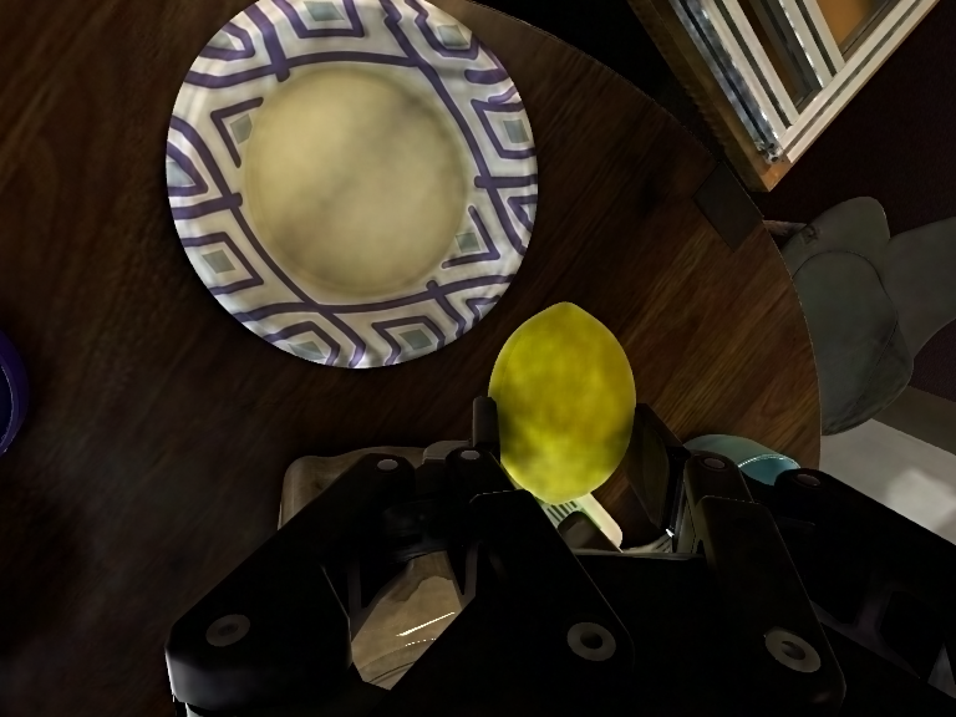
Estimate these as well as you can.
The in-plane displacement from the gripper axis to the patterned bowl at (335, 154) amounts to 9 centimetres left and 9 centimetres up.
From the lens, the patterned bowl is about 24 centimetres away.
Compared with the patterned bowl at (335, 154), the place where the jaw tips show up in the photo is lower.
